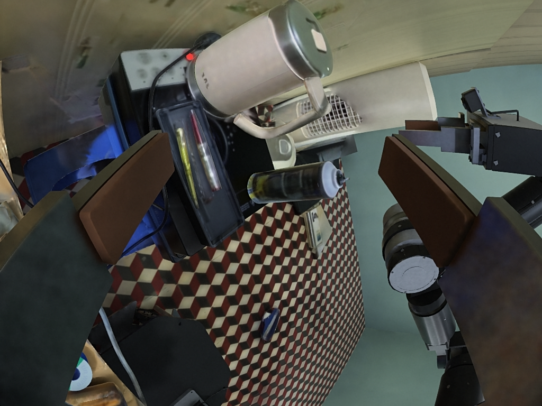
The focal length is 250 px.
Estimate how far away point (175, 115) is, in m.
0.378
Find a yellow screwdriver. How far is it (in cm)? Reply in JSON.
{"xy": [179, 131], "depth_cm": 36.9}
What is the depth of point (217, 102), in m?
0.419
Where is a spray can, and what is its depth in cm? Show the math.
Pixel: (286, 181)
Endpoints: (297, 166), (299, 200)
Size in pixels = sqrt((299 - 297)**2 + (200 - 166)**2) = 34 px
Real size ~ 6.7 cm
Depth = focal length * real size / size in pixels = 250 * 6.7 / 34 = 49.3 cm
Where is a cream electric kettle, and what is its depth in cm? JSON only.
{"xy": [272, 39], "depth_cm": 29.6}
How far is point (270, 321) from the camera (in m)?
1.408
